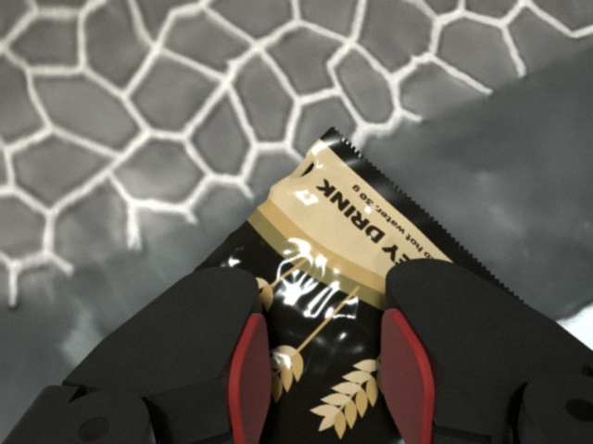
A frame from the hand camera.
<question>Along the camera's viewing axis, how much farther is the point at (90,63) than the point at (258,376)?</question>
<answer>8.1 centimetres</answer>
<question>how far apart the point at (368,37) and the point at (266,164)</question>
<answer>7.0 centimetres</answer>
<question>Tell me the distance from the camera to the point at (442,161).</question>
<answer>21.2 centimetres</answer>
